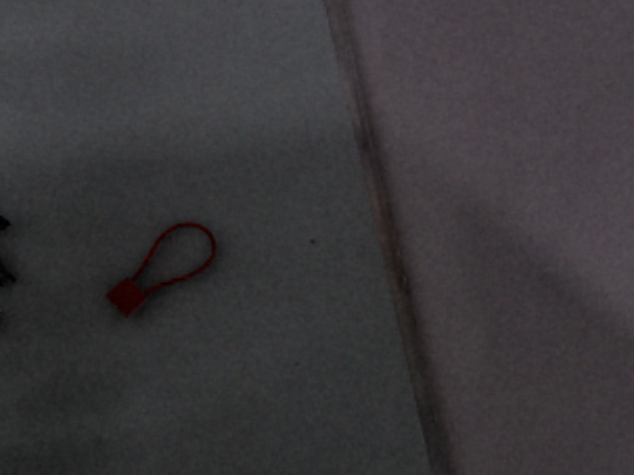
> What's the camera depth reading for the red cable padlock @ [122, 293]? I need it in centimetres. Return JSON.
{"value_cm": 99.5}
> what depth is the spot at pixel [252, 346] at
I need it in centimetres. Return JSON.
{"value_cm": 102.1}
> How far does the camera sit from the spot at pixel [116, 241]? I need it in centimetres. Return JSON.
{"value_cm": 103.2}
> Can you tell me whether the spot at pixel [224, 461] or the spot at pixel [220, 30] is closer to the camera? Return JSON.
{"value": "spot at pixel [224, 461]"}
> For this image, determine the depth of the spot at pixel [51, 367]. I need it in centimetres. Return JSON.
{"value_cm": 97.7}
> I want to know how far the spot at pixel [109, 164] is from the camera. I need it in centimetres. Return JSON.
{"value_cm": 105.9}
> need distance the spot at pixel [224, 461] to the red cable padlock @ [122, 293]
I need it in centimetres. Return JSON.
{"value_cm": 21.3}
